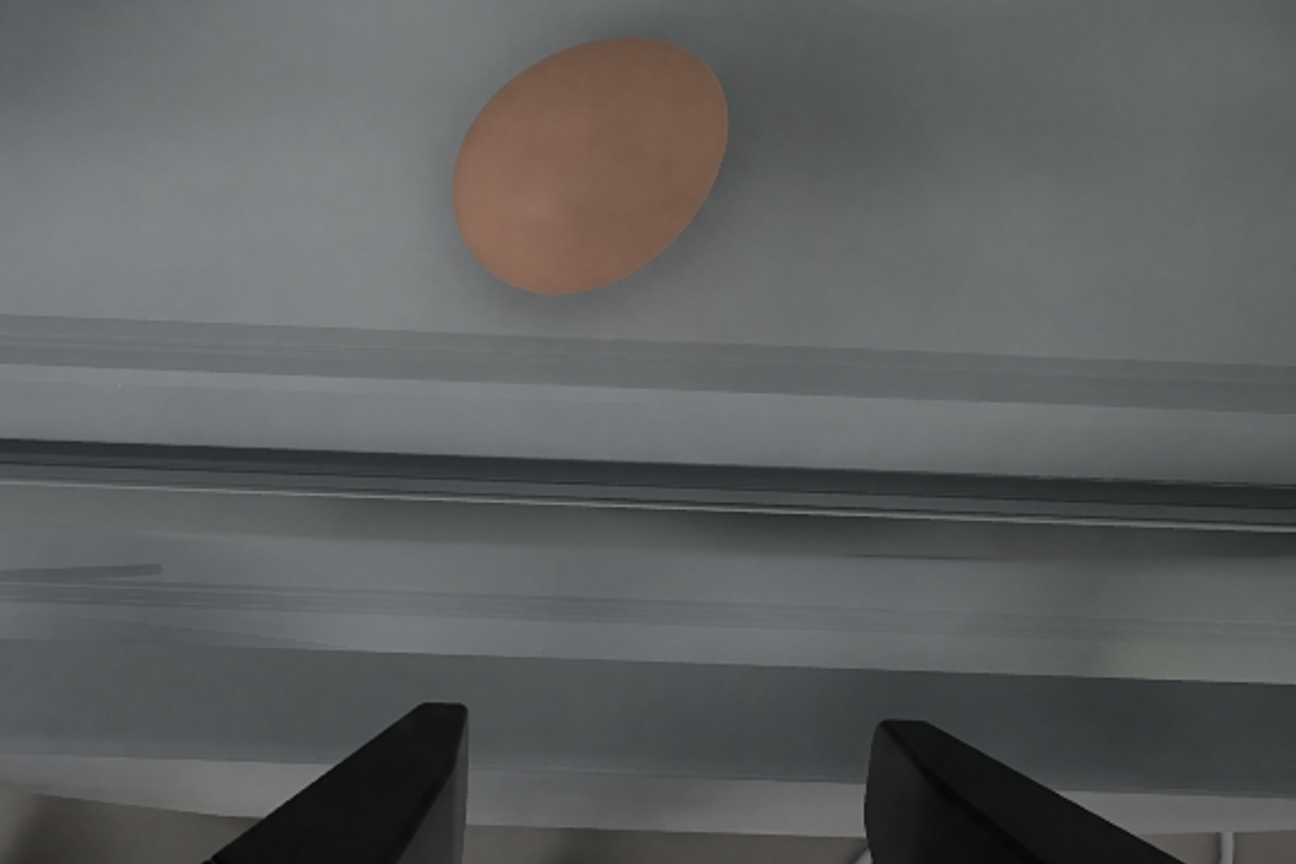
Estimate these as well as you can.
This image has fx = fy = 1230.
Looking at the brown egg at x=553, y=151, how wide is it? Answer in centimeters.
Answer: about 5.6 cm
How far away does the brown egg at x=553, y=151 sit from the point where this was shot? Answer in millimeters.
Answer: about 213 mm
